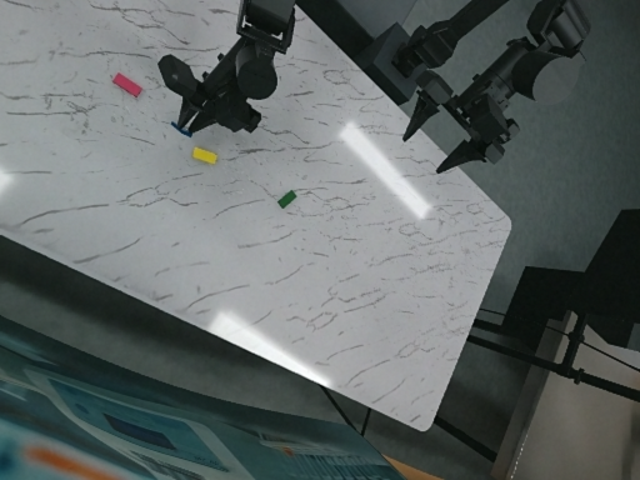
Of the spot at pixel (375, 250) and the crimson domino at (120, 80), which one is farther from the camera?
spot at pixel (375, 250)
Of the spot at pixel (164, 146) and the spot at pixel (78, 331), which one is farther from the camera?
spot at pixel (78, 331)
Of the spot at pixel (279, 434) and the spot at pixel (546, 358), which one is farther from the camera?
spot at pixel (546, 358)
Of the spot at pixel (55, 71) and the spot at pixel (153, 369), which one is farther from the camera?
spot at pixel (153, 369)
